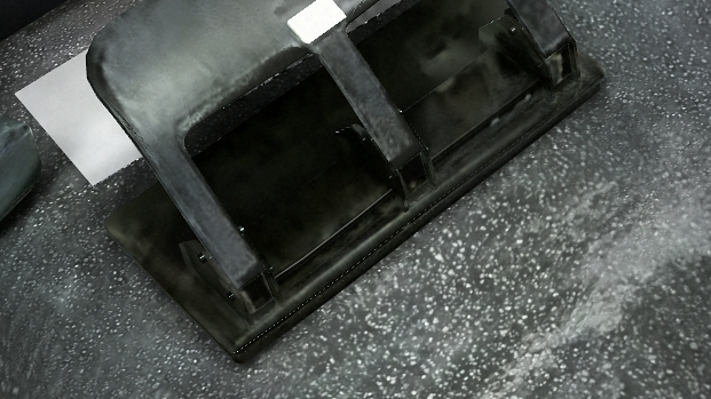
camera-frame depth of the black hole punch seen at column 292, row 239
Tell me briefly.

Its depth is about 82cm.

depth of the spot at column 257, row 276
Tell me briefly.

Its depth is about 78cm.

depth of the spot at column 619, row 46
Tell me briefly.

Its depth is about 91cm.

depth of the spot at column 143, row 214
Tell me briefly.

Its depth is about 86cm.

